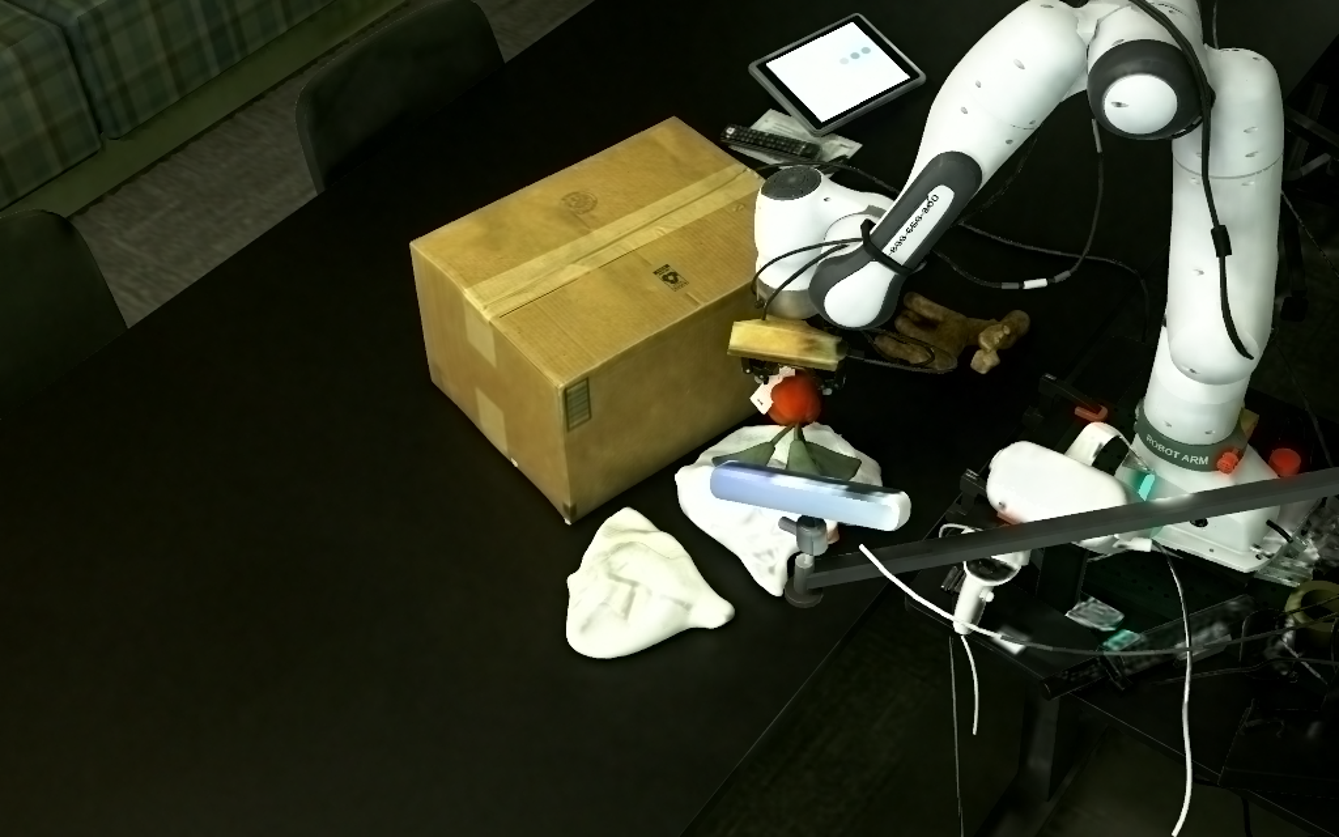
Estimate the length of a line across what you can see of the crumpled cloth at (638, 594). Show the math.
True size ≈ 18.9 cm
Edge pixels: (574, 649), (687, 553)
Size in the image = √((687 − 574)² + (649 − 553)²) = 148 px
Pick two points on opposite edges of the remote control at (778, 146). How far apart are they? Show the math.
True size ≈ 17.6 cm
Edge pixels: (722, 133), (819, 156)
Size in the image = √((819 − 722)² + (156 − 133)²) = 100 px
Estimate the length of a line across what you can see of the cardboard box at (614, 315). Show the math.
True size ≈ 43.7 cm
Edge pixels: (548, 176), (682, 456)
Size in the image = √((682 − 548)² + (456 − 176)²) = 310 px
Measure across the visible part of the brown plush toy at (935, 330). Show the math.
True size ≈ 17.5 cm
Edge pixels: (894, 323), (1013, 344)
Size in the image = √((1013 − 894)² + (344 − 323)²) = 121 px
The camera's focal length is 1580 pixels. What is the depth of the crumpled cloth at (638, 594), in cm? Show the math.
Depth = focal length × true size / size in the image = 1580 × 18.9 / 148 = 201.8 cm
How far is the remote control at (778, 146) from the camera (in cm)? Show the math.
Depth = focal length × true size / size in the image = 1580 × 17.6 / 100 = 278.1 cm
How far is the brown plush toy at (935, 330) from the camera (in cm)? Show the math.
Depth = focal length × true size / size in the image = 1580 × 17.5 / 121 = 228.5 cm
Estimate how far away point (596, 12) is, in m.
3.049
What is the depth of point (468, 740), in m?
1.909
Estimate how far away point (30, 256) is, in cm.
254.2
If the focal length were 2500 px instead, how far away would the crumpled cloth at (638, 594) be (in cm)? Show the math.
Depth = focal length × true size / size in the image = 2500 × 18.9 / 148 = 319.3 cm
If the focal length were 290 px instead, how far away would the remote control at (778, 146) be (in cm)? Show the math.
Depth = focal length × true size / size in the image = 290 × 17.6 / 100 = 51.0 cm
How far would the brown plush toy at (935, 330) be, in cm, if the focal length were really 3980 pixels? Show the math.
Depth = focal length × true size / size in the image = 3980 × 17.5 / 121 = 575.6 cm
